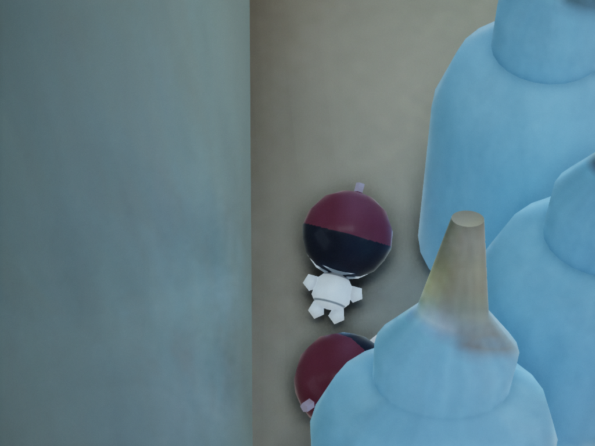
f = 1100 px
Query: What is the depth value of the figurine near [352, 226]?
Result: ~0.245 metres
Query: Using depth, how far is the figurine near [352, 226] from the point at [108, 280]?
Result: ~0.129 metres
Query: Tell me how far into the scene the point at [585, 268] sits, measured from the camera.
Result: ~0.178 metres
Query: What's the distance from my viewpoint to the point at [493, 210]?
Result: ~0.223 metres
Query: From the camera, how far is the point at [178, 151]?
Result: ~0.174 metres
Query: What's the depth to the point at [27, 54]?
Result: ~0.098 metres
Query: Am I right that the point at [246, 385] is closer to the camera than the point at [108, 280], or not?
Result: no
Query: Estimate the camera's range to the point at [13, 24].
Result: ~0.094 metres
